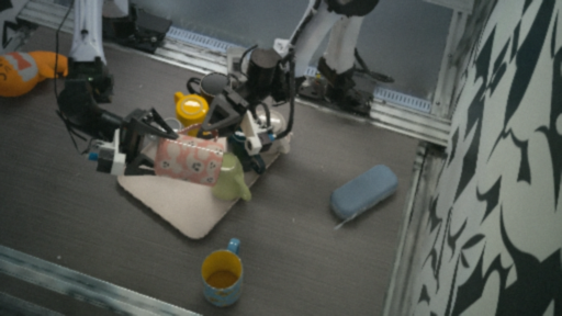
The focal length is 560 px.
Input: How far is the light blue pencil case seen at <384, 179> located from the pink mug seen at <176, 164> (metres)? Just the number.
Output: 0.55
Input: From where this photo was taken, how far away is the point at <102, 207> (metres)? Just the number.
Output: 1.32
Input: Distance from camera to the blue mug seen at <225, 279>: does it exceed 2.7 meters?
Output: no
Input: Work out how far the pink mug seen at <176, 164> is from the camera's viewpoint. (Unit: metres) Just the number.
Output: 1.05
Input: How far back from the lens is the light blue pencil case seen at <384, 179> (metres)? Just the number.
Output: 1.36
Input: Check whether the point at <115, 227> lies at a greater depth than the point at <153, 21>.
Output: no
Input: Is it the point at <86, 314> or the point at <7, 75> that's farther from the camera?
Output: point at <7, 75>
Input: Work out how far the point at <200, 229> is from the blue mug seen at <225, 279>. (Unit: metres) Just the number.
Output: 0.13
